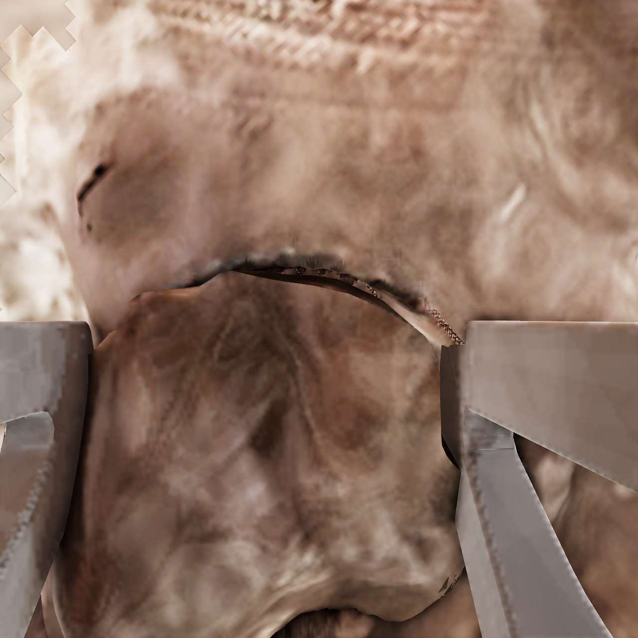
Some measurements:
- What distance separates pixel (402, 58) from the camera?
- Roughly 66 mm
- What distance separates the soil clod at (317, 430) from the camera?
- Roughly 73 mm
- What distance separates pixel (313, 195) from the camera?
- Roughly 65 mm
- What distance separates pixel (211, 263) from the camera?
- Roughly 76 mm
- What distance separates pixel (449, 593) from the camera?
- Roughly 86 mm
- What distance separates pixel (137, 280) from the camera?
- Roughly 76 mm
